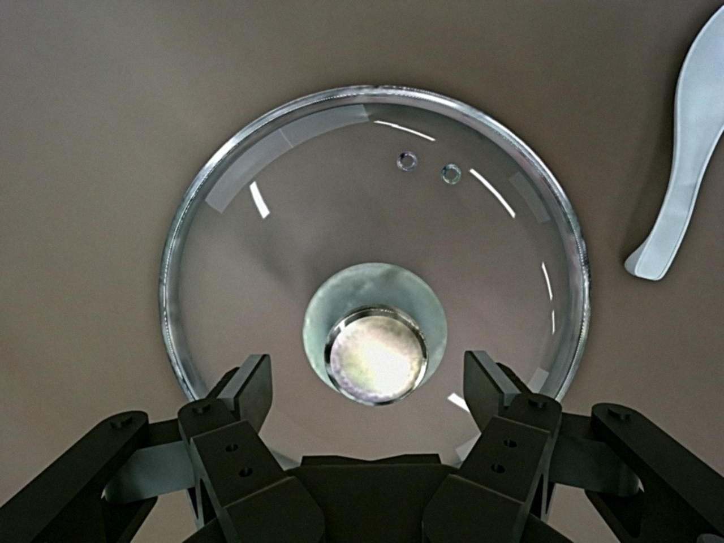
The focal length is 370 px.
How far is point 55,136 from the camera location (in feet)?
0.674

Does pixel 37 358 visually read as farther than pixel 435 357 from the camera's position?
Yes

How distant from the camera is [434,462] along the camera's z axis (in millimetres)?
82

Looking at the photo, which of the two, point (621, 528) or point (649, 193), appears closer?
point (621, 528)

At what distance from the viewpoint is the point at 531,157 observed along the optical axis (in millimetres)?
191

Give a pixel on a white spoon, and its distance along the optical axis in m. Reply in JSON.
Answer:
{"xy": [699, 96], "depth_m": 0.196}

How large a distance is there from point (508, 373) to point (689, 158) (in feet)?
0.540

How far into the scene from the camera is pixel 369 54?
19.6 cm

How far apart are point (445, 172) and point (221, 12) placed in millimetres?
143

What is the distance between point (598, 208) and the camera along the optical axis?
0.210m

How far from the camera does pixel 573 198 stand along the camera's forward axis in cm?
20.9

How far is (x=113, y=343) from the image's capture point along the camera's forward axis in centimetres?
22.8

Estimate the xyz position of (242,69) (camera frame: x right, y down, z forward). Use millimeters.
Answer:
(-63, -107, 198)

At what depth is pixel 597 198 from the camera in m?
0.209

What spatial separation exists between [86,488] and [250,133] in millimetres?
162

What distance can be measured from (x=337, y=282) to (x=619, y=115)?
176 millimetres

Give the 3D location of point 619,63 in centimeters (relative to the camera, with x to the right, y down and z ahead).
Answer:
(13.5, -10.9, 19.6)

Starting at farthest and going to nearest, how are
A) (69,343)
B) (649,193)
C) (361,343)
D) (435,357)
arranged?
(69,343) → (649,193) → (435,357) → (361,343)
